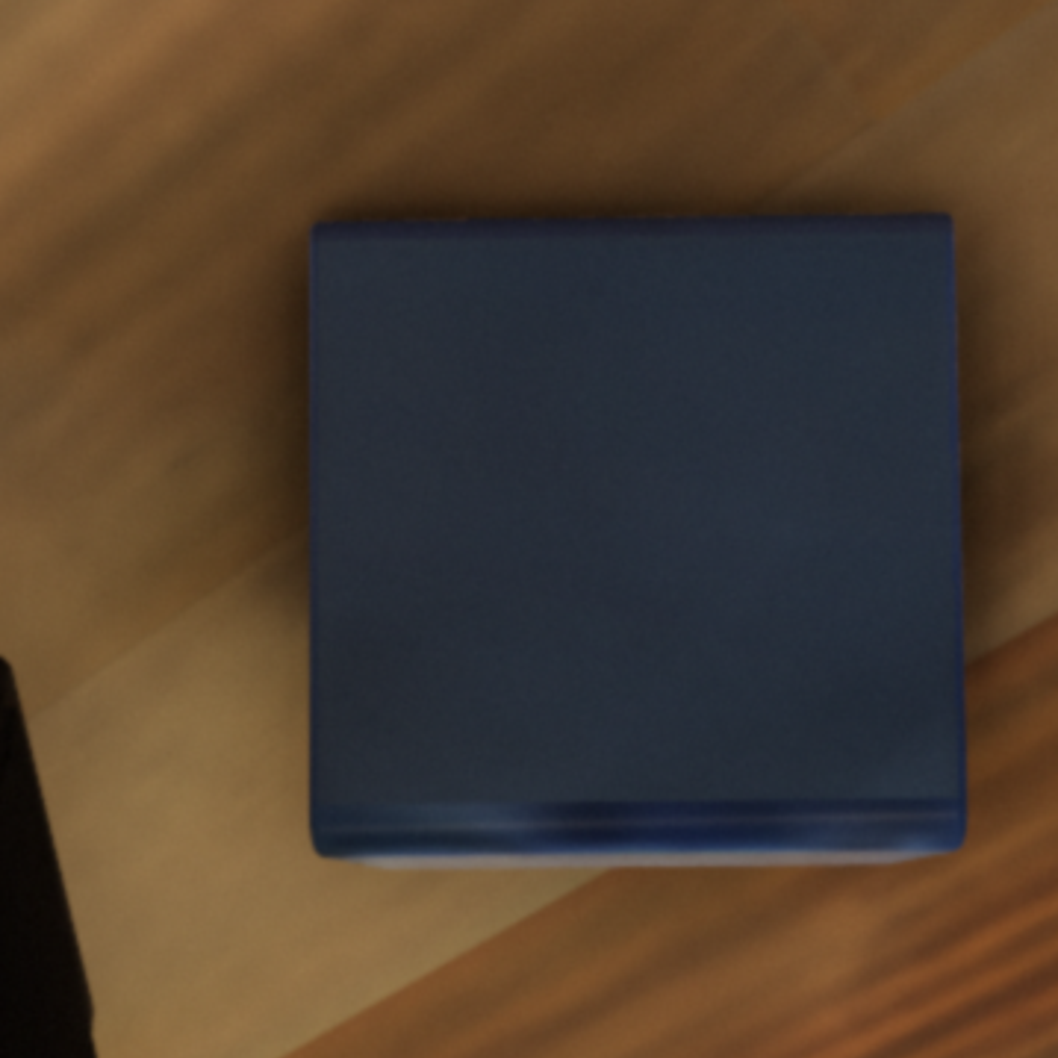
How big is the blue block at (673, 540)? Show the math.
Physical size ≈ 2.9 cm
Edges: (309, 544), (960, 538)
Size in pixels = √((960 - 309)² + (544 - 538)²) = 651 px
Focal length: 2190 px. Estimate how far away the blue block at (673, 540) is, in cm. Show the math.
Distance from the camera = focal length · physical size / size in pixels = 2190 · 2.9 / 651 = 9.8 cm
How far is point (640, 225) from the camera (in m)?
0.098
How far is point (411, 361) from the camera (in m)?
0.097
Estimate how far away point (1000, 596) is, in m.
0.112
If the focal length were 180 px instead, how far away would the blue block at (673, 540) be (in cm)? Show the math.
Distance from the camera = focal length · physical size / size in pixels = 180 · 2.9 / 651 = 0.8 cm
